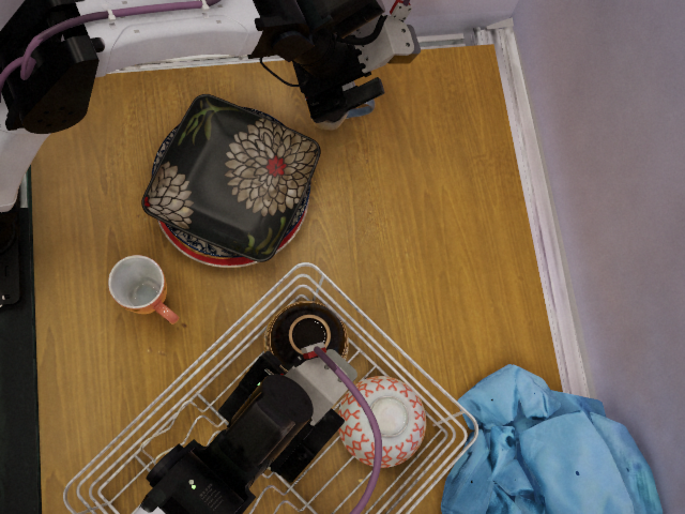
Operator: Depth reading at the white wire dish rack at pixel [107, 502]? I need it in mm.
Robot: 974 mm.
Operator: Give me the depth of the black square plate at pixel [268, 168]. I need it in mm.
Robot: 1081 mm.
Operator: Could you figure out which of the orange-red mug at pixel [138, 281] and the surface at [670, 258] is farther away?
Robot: The orange-red mug at pixel [138, 281].
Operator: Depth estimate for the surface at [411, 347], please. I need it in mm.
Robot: 1081 mm.
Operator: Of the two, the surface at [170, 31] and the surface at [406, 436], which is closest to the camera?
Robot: The surface at [170, 31].
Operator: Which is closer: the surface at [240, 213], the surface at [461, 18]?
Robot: The surface at [240, 213].
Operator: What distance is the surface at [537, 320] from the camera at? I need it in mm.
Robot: 1105 mm.
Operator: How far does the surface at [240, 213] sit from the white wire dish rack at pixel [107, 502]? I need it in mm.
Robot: 406 mm.
